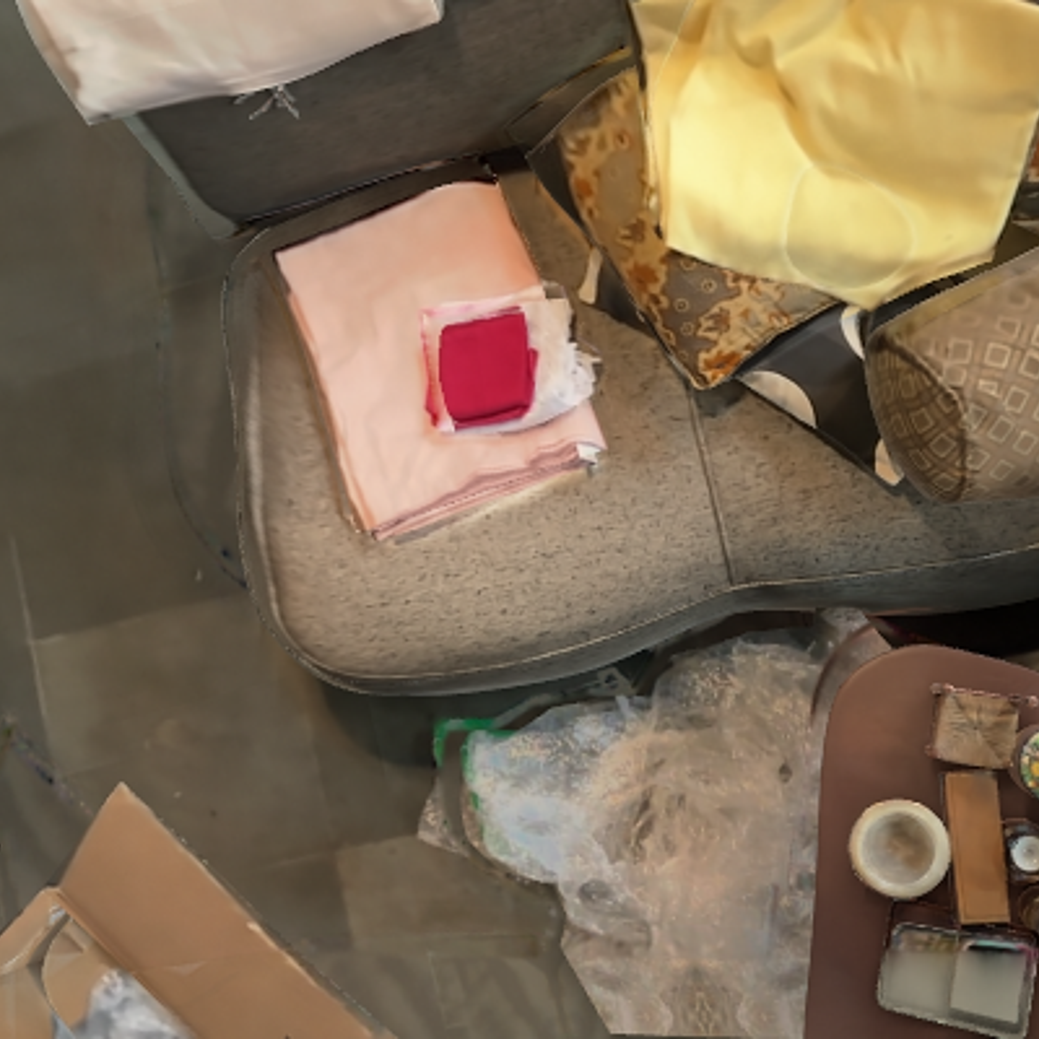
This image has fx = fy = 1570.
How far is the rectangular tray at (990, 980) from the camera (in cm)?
177.4
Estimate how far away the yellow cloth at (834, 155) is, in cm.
169.5
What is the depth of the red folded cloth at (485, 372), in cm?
197.0
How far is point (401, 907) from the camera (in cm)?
241.7
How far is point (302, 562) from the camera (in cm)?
202.2
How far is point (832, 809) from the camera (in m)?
1.918
